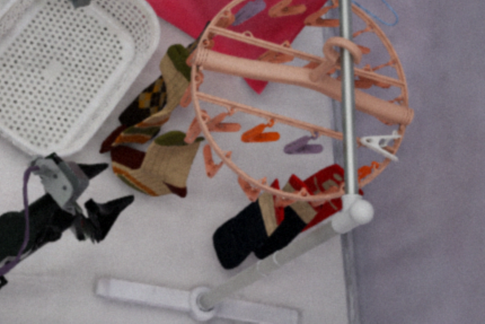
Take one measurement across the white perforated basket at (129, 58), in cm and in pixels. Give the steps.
Actual size ≈ 24.5 cm
Edge pixels: (2, 10), (118, 103)
Apparent size = √((118 − 2)² + (103 − 10)²) = 149 px
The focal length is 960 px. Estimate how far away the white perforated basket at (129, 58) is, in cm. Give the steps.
Distance from the camera = focal length × actual size / apparent size = 960 × 24.5 / 149 = 157.9 cm
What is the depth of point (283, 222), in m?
1.51
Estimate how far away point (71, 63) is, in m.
1.68
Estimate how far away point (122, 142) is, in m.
1.65
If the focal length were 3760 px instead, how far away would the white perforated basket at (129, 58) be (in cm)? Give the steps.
Distance from the camera = focal length × actual size / apparent size = 3760 × 24.5 / 149 = 618.3 cm
